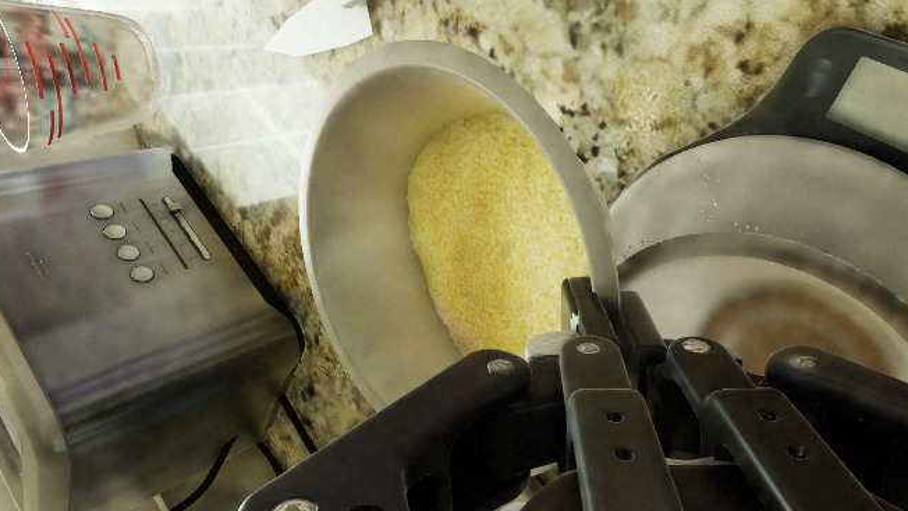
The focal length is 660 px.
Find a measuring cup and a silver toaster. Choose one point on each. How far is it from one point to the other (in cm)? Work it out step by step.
Measuring cup: pixel (28, 96), depth ≈ 49.7 cm
Silver toaster: pixel (132, 323), depth ≈ 47.2 cm
Gap across the image ≈ 19.2 cm
Depth gap = 49.7 - 47.2 = 2.5 cm
Straight-line distance = √(gap across the image² + depth gap²) = √(19.2² + 2.5²) = 19.4 cm
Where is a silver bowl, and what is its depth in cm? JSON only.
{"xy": [373, 247], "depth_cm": 25.2}
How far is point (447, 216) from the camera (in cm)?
23.4
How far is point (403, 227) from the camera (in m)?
0.26
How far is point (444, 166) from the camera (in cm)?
23.2
